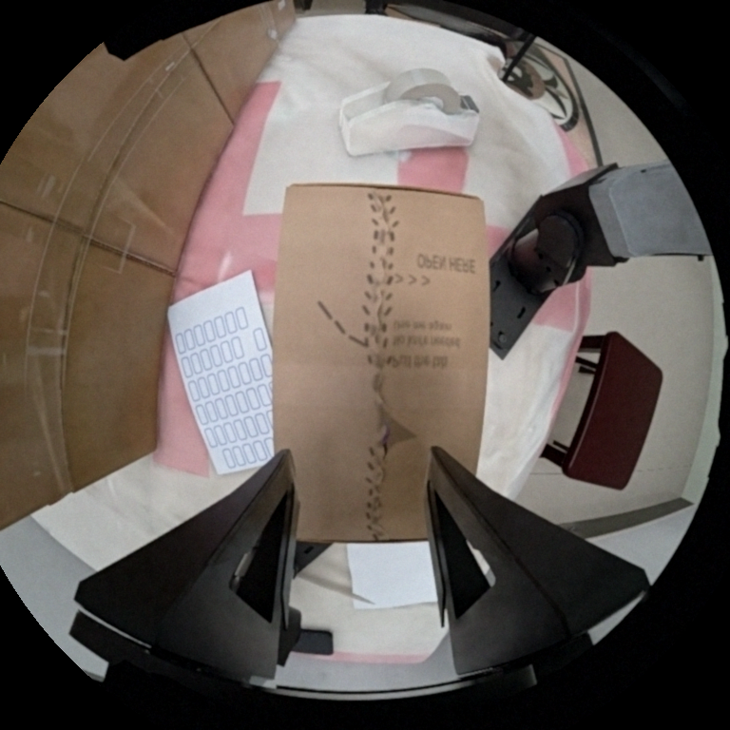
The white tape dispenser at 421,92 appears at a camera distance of 0.181m.
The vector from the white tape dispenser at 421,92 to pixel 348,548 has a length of 0.489m.
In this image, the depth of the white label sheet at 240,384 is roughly 0.272m.
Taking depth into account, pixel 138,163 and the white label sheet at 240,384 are 0.240m apart.
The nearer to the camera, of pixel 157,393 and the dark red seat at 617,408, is pixel 157,393.
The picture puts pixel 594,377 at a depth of 0.474m.
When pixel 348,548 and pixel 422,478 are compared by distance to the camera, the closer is pixel 422,478.
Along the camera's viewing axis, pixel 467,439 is 0.141m out.
